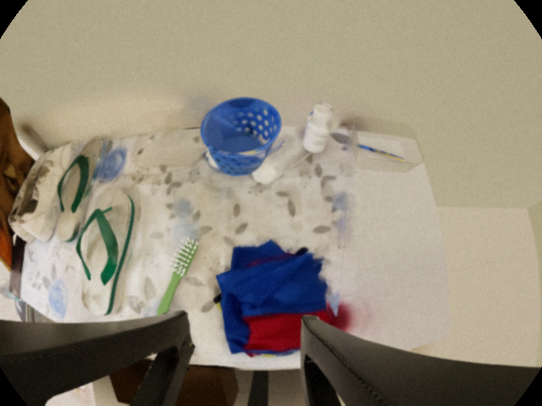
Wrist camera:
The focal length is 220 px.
* **foreground pick, the blue perforated basket vs the white bottle at <318, 118>:** The white bottle
* **the flip flop at <91, 161> distance from the green brush at <192, 246>:** 36.4 cm
* **the flip flop at <91, 161> distance to camera:** 40.4 cm
* **estimated depth of the green brush at <192, 246>:** 34.2 cm
* **breadth of the white bottle at <318, 118>:** 4.5 cm
